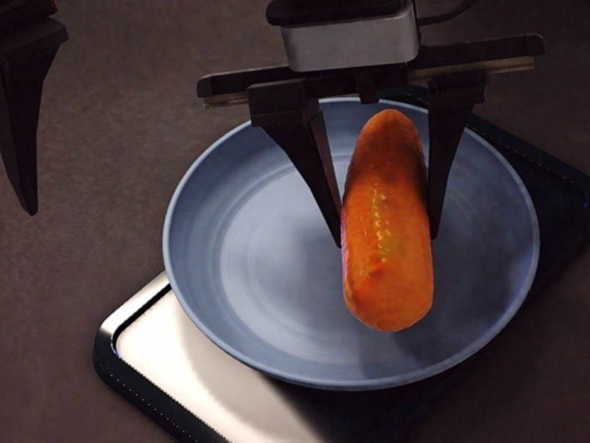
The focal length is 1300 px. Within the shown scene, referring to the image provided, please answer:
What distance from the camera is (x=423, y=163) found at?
681mm

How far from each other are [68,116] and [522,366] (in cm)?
32.2

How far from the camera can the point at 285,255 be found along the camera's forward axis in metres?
0.700

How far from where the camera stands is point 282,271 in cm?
69.3

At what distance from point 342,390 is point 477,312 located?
9.1 cm

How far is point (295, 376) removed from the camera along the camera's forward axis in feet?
2.032

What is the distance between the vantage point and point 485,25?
83.5 centimetres

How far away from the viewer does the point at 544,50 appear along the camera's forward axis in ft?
2.068

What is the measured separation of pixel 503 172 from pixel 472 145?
0.088 feet

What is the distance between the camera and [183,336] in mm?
677

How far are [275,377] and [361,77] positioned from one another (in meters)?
0.151

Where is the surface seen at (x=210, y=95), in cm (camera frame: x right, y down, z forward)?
(-4.3, -6.4, 65.7)

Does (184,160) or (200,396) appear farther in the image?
(184,160)

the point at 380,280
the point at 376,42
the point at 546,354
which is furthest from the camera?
the point at 546,354

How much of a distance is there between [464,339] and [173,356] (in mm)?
149

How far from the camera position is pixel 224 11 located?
857mm

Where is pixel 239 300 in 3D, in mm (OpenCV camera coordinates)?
(-29, 42, 681)

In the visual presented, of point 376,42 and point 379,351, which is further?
point 379,351

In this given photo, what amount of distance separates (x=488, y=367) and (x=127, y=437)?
0.186m

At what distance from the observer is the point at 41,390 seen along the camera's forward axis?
665mm

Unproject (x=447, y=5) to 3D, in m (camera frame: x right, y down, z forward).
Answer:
(0.100, -0.142, 0.850)

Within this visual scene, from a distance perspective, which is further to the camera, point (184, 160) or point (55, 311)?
point (184, 160)

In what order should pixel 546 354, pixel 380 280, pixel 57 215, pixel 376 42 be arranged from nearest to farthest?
pixel 376 42 < pixel 380 280 < pixel 546 354 < pixel 57 215
